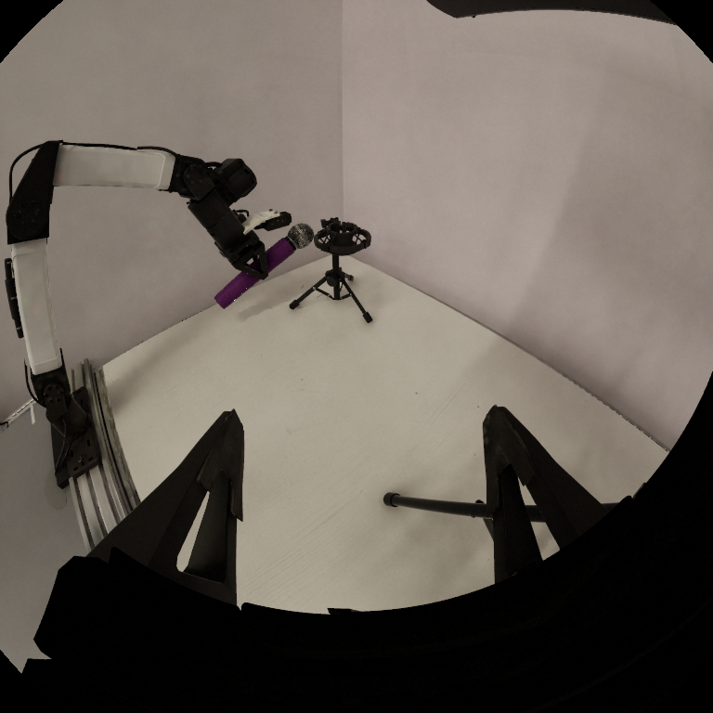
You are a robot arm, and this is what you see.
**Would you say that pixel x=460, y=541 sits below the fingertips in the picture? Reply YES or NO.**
YES.

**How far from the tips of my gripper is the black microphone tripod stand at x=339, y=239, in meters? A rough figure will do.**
Estimated at 0.43 meters.

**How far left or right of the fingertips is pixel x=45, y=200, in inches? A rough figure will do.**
Best guess: 15 inches left.

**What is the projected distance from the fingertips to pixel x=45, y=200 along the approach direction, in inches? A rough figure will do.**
9 inches along the approach axis.

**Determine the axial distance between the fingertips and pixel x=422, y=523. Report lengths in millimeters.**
38 millimeters ahead.

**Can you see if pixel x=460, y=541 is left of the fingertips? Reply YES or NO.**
NO

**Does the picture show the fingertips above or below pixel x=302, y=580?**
The fingertips appear above pixel x=302, y=580 in the picture.

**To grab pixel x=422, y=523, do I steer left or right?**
I'm going with right.

